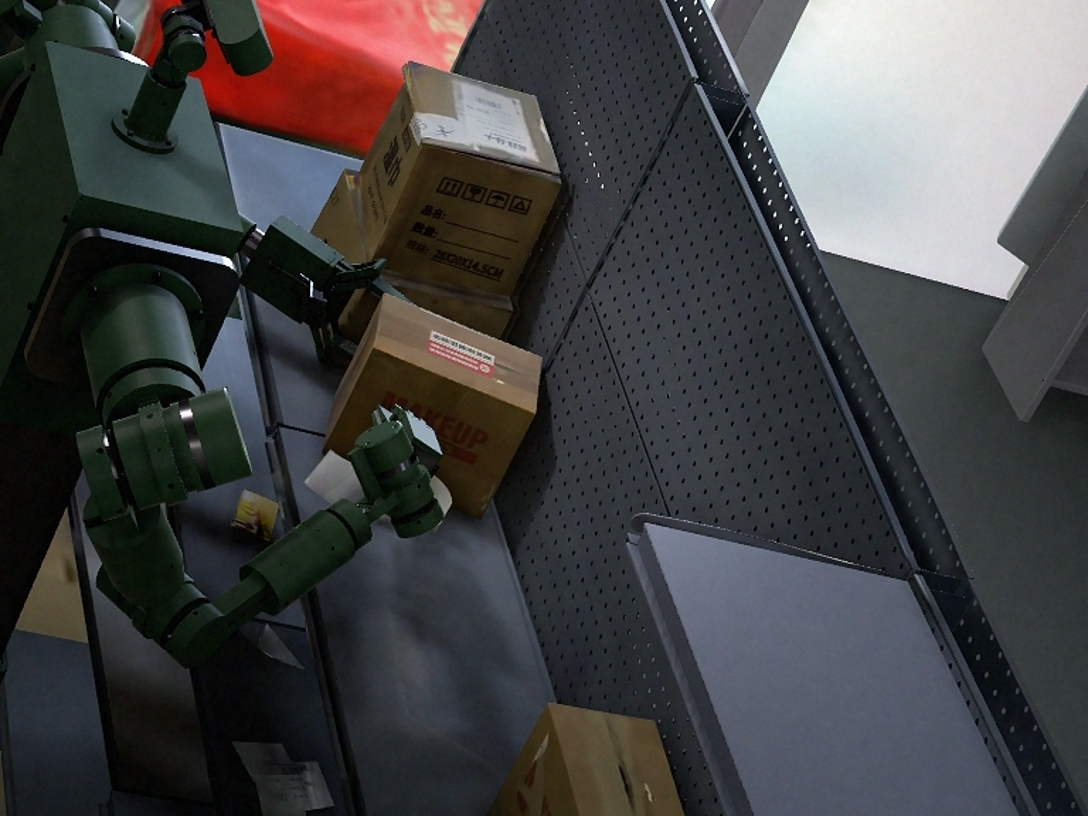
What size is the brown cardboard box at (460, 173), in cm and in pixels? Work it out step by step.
Physical size ≈ 26.7 cm
Edges: (431, 279), (487, 82)
Size in pixels = √((487 - 431)² + (279 - 82)²) = 205 px
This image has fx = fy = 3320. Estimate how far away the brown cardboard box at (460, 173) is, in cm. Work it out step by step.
Distance from the camera = focal length × physical size / size in pixels = 3320 × 26.7 / 205 = 432.4 cm
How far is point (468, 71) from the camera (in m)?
4.50
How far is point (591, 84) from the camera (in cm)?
410.2
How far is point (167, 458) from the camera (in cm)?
310.3
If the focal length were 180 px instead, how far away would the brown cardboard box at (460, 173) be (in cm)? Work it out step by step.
Distance from the camera = focal length × physical size / size in pixels = 180 × 26.7 / 205 = 23.4 cm
